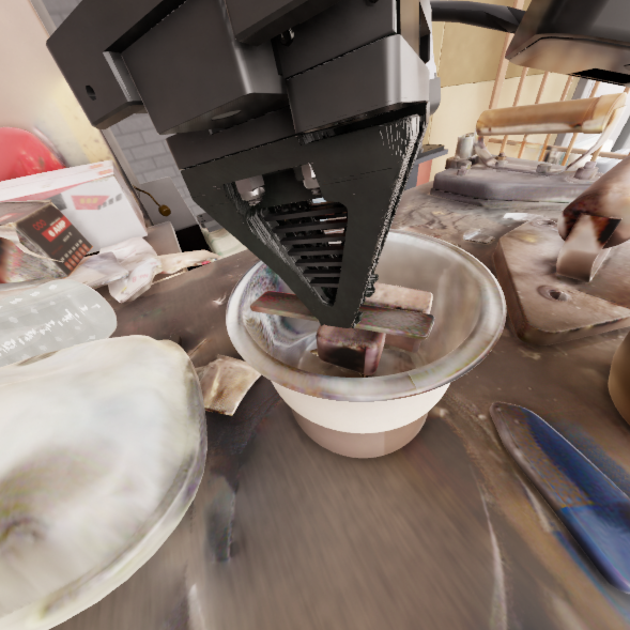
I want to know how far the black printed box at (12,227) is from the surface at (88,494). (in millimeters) 379 millimeters
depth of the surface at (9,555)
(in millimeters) 85 millimeters
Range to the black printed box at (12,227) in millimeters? 284 millimeters
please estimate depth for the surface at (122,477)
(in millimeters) 103 millimeters
